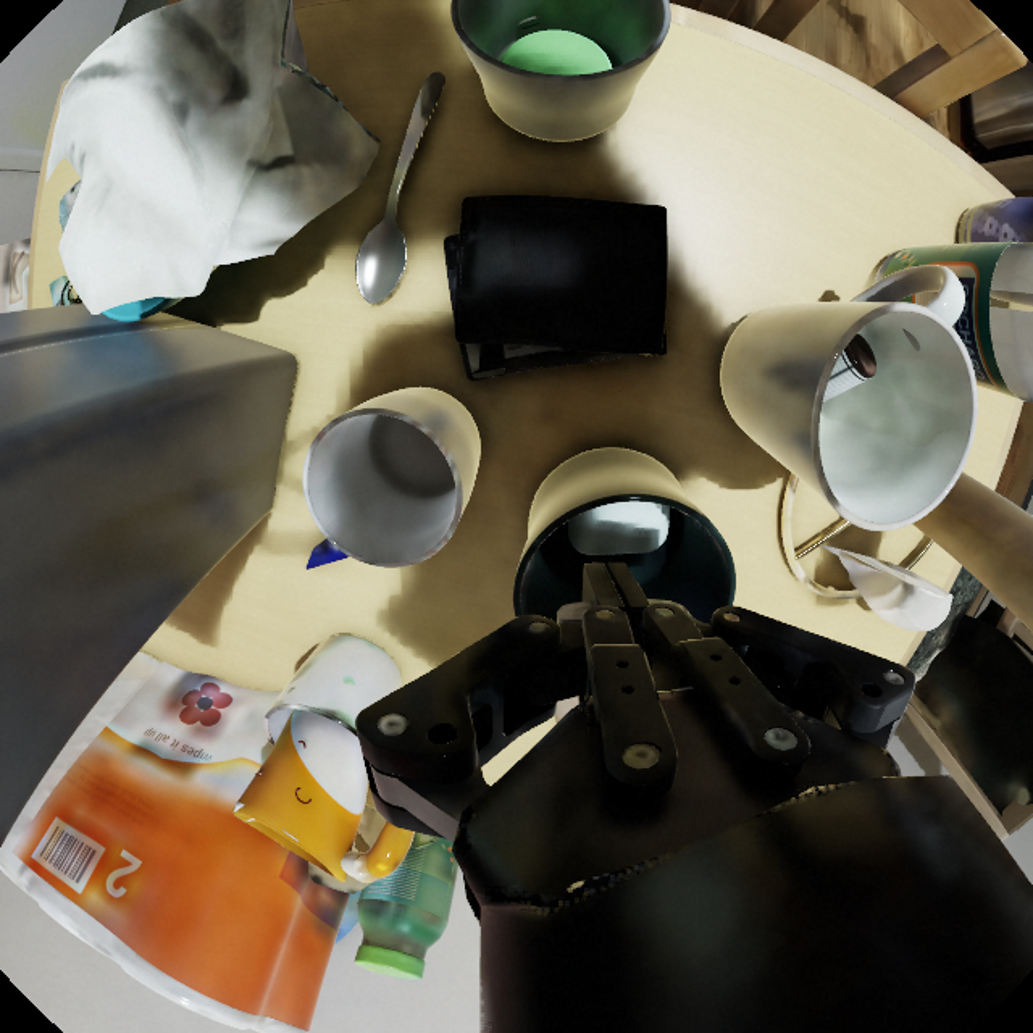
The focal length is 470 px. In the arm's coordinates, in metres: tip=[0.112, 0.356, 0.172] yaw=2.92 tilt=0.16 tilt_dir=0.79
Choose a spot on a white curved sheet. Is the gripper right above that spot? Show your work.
White curved sheet: pixel (894, 602)
Spot straight below the gripper: (586, 489)
Gap right in the picture: about 0.224 m
Gap up in the picture: about -0.064 m
Picture right, in the arm's axes = (cos(yaw), sin(yaw)) = (cos(2.92), sin(2.92)) = (-0.976, 0.220)
Picture up, in the arm's axes = (-sin(yaw), cos(yaw)) = (-0.220, -0.976)
Move = gap right * picture right + gap up * picture up = 0.224 * (-0.976, 0.220) + (-0.064) * (-0.220, -0.976) = (-0.205, 0.112) m
Goal = tip + move = (0.112, 0.356) + (-0.205, 0.112) = (-0.093, 0.468) m
Distance to move = sqrt((-0.205)^2 + 0.112^2) = 0.234 m
Lined up (within 0.02 m)? 0.234 >= 0.02, so no
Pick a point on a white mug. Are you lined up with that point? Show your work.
White mug: pixel (405, 475)
Spot straight below the gripper: (586, 489)
Gap right in the picture: about -0.108 m
Gap up in the picture: about 0.000 m
Picture right, in the arm's axes = (cos(yaw), sin(yaw)) = (cos(2.92), sin(2.92)) = (-0.976, 0.220)
Picture up, in the arm's axes = (-sin(yaw), cos(yaw)) = (-0.220, -0.976)
Move = gap right * picture right + gap up * picture up = -0.108 * (-0.976, 0.220) + 0.000 * (-0.220, -0.976) = (0.105, -0.024) m
Goal = tip + move = (0.112, 0.356) + (0.105, -0.024) = (0.217, 0.332) m
Distance to move = sqrt(0.105^2 + (-0.024)^2) = 0.108 m
Lined up (within 0.02 m)? 0.108 >= 0.02, so no
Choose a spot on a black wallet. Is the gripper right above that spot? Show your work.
Black wallet: pixel (612, 267)
Spot straight below the gripper: (586, 489)
Gap right in the picture: about 0.009 m
Gap up in the picture: about 0.120 m
Picture right, in the arm's axes = (cos(yaw), sin(yaw)) = (cos(2.92), sin(2.92)) = (-0.976, 0.220)
Picture up, in the arm's axes = (-sin(yaw), cos(yaw)) = (-0.220, -0.976)
Move = gap right * picture right + gap up * picture up = 0.009 * (-0.976, 0.220) + 0.120 * (-0.220, -0.976) = (-0.035, -0.115) m
Goal = tip + move = (0.112, 0.356) + (-0.035, -0.115) = (0.077, 0.241) m
Distance to move = sqrt((-0.035)^2 + (-0.115)^2) = 0.120 m
Lined up (within 0.02 m)? 0.120 >= 0.02, so no
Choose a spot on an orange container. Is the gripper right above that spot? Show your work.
Orange container: pixel (297, 785)
Spot straight below the gripper: (586, 489)
Gap right in the picture: about -0.166 m
Gap up in the picture: about -0.155 m
Picture right, in the arm's axes = (cos(yaw), sin(yaw)) = (cos(2.92), sin(2.92)) = (-0.976, 0.220)
Picture up, in the arm's axes = (-sin(yaw), cos(yaw)) = (-0.220, -0.976)
Move = gap right * picture right + gap up * picture up = -0.166 * (-0.976, 0.220) + (-0.155) * (-0.220, -0.976) = (0.196, 0.115) m
Goal = tip + move = (0.112, 0.356) + (0.196, 0.115) = (0.308, 0.471) m
Distance to move = sqrt(0.196^2 + 0.115^2) = 0.227 m
Lined up (within 0.02 m)? 0.227 >= 0.02, so no
